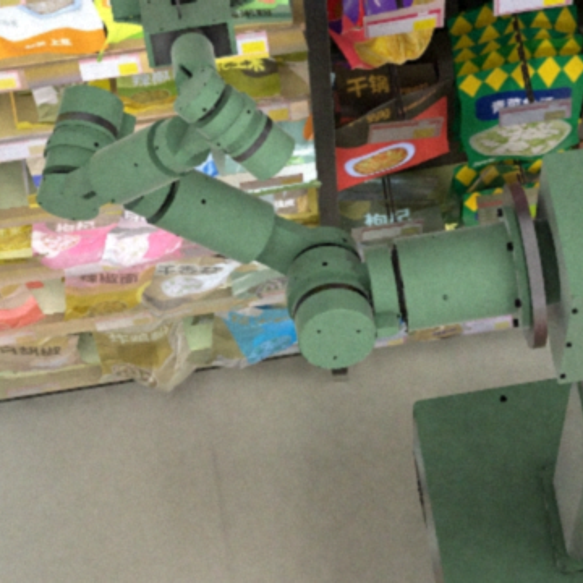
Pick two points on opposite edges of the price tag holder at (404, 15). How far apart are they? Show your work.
Actual size ≈ 10.1 cm
Edges: (362, 22), (443, 10)
Size in the image = sqrt((443 - 362)^2 + (22 - 10)^2) = 82 px
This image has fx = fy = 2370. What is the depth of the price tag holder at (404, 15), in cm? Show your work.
Depth = focal length * actual size / size in the image = 2370 * 10.1 / 82 = 291.9 cm
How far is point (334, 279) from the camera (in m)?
2.638
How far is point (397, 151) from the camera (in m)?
3.440
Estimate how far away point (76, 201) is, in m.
2.531
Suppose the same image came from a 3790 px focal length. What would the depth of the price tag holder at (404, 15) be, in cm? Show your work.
Depth = focal length * actual size / size in the image = 3790 * 10.1 / 82 = 466.8 cm
